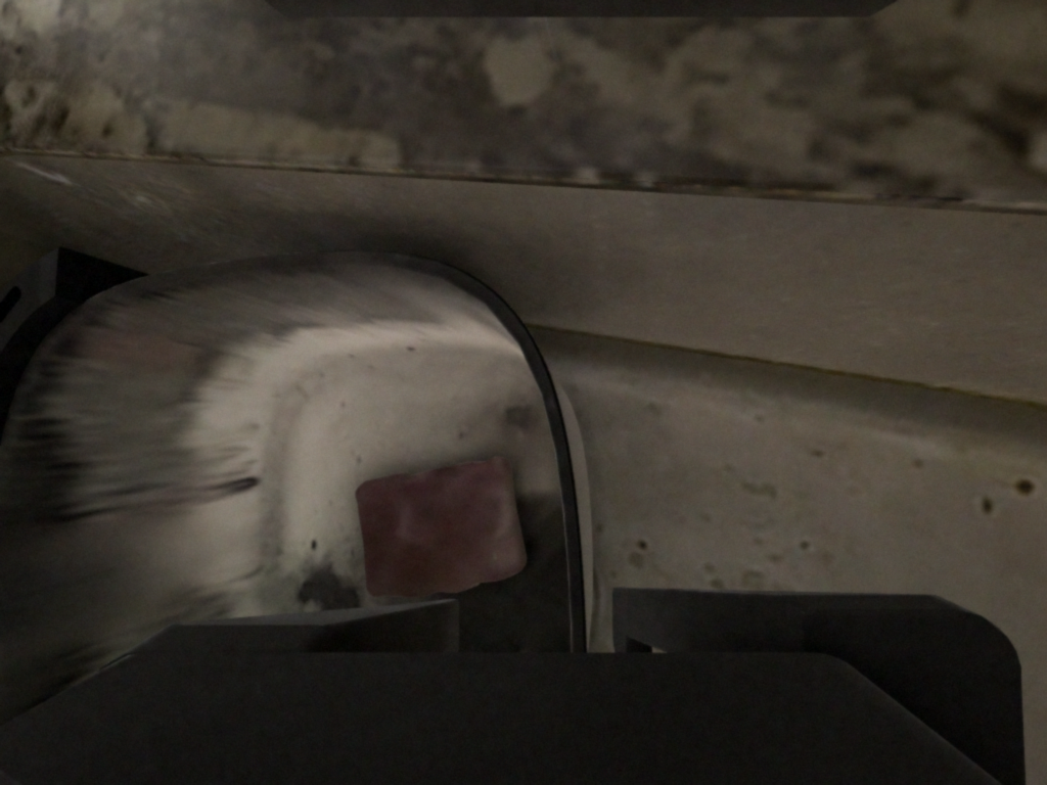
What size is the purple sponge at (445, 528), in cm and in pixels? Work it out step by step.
True span ≈ 9.1 cm
Edges: (363, 542), (518, 517)
Apparent span = √((518 − 363)² + (542 − 517)²) = 157 px
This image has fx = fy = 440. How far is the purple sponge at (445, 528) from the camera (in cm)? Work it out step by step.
Distance from the camera = focal length × true span / apparent span = 440 × 9.1 / 157 = 25.5 cm
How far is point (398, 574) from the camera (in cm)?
24.2
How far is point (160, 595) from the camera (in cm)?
22.1
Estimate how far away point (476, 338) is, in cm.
22.4
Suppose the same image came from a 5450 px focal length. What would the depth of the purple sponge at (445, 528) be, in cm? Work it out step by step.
Distance from the camera = focal length × true span / apparent span = 5450 × 9.1 / 157 = 315.9 cm
